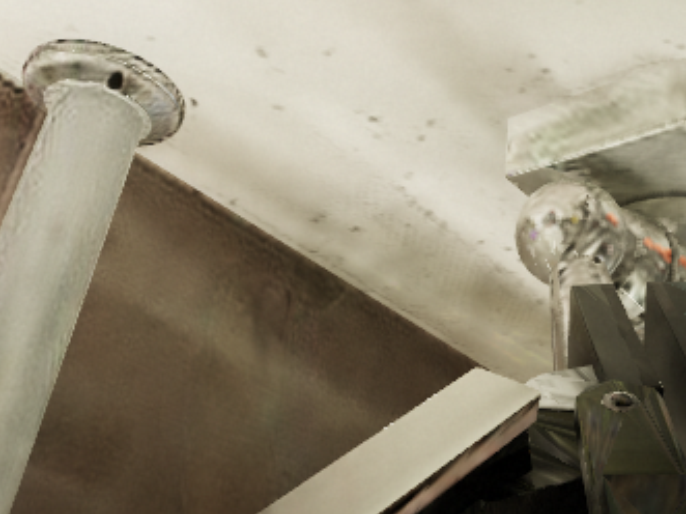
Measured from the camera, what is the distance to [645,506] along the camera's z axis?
98 millimetres

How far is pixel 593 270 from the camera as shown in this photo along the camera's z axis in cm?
20.1

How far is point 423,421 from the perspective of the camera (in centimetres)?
11.6

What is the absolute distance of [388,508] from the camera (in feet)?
0.332

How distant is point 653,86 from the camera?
0.713ft

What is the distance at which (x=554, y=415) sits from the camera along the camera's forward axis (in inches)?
5.21

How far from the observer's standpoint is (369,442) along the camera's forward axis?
112mm
